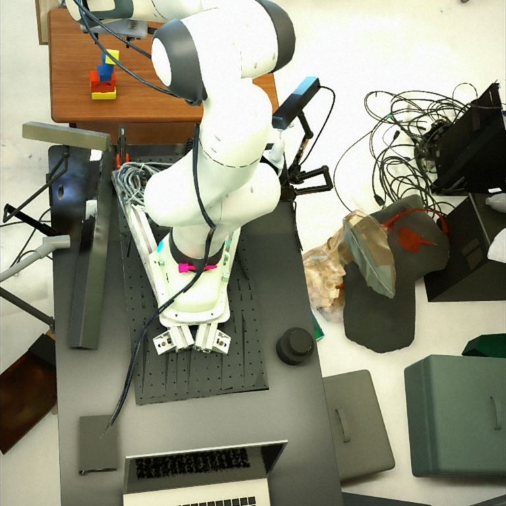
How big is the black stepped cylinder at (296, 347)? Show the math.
Real size ≈ 7.9 cm
Opposite edges: (282, 334), (307, 358)
Apparent size = √((307 − 282)² + (358 − 334)²) = 35 px
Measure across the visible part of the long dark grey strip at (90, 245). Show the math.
Real size ≈ 6.3 cm
Opposite edges: (79, 244), (107, 247)
Apparent size = √((107 − 79)² + (247 − 244)²) = 28 px
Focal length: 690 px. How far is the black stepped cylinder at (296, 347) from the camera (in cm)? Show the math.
Depth = focal length × real size / apparent size = 690 × 7.9 / 35 = 155.7 cm
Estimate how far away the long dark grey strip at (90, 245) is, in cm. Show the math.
Depth = focal length × real size / apparent size = 690 × 6.3 / 28 = 155.2 cm
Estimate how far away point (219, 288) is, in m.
1.505
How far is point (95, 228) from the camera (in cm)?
161.1
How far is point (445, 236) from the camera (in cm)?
243.8
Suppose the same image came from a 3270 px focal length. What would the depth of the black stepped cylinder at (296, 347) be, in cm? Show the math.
Depth = focal length × real size / apparent size = 3270 × 7.9 / 35 = 738.1 cm
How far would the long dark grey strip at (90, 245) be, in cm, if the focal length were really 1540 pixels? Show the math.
Depth = focal length × real size / apparent size = 1540 × 6.3 / 28 = 346.5 cm
